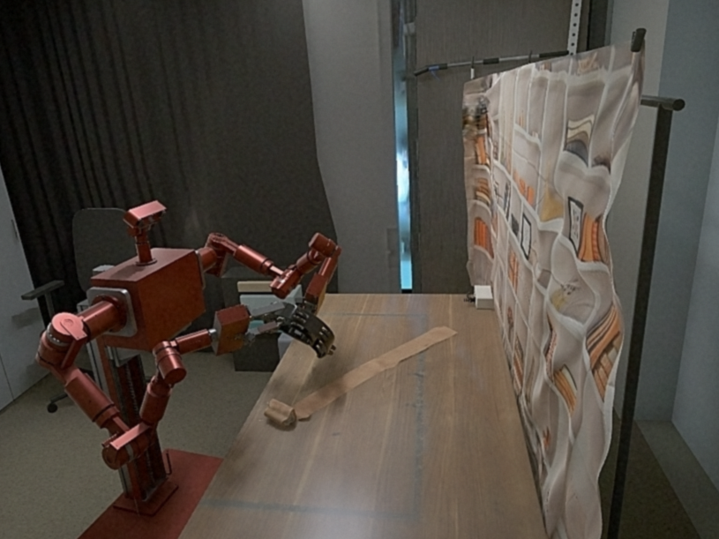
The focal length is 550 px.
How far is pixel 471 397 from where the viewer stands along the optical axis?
156.4 cm

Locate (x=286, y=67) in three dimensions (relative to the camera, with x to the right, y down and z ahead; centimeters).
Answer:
(-41.5, -113.7, 307.9)

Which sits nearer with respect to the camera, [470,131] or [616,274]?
[470,131]

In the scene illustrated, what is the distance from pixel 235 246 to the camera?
2.032 metres

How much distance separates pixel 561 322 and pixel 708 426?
1.826 metres

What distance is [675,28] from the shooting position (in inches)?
88.95

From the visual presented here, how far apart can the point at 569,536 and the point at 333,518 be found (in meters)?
0.462

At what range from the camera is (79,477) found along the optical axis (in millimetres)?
2620

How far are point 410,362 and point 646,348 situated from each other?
155.1 centimetres

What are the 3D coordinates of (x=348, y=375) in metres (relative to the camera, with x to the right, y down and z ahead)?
(-0.038, 0.332, 1.713)

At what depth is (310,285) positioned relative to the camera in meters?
1.646

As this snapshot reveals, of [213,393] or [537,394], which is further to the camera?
[213,393]

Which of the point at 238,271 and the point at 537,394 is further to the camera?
the point at 238,271

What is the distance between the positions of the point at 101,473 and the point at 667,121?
2776 mm

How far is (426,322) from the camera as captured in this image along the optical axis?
2.053 metres

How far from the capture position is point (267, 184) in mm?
3320

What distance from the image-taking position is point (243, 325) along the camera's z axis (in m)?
1.367
